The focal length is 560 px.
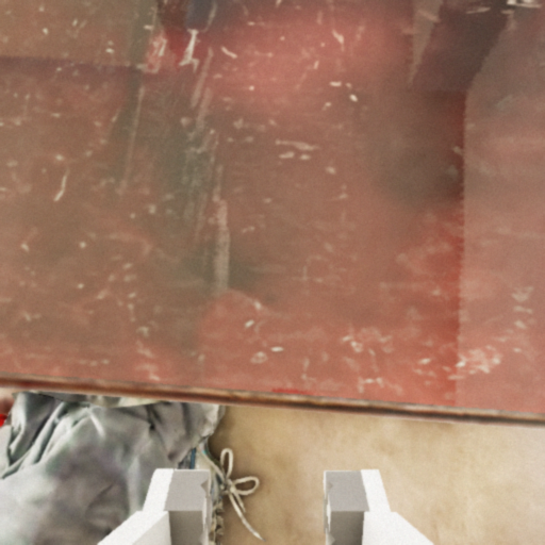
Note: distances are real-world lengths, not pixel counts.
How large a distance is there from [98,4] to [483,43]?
14.0cm

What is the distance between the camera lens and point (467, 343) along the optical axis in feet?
0.570

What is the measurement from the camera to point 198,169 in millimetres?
189

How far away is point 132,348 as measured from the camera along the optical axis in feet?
0.576

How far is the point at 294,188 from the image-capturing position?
0.612ft

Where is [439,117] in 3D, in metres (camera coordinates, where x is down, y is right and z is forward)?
(-0.053, 0.057, 0.191)

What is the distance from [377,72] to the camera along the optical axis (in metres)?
0.196

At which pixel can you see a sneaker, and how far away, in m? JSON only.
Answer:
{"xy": [219, 480], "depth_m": 0.858}

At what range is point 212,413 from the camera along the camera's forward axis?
0.898m

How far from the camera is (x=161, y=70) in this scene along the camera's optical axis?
198 mm

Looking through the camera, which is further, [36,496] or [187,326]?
[36,496]

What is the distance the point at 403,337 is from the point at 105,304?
3.75 inches

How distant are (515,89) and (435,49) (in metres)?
0.031

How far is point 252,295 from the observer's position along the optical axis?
7.03 inches

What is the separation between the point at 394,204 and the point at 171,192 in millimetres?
74

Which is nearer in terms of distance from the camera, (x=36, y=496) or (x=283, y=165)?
(x=283, y=165)

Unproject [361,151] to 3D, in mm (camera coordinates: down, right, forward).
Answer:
(-41, 30, 189)

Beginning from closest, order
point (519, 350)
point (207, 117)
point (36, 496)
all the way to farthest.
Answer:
point (519, 350) → point (207, 117) → point (36, 496)
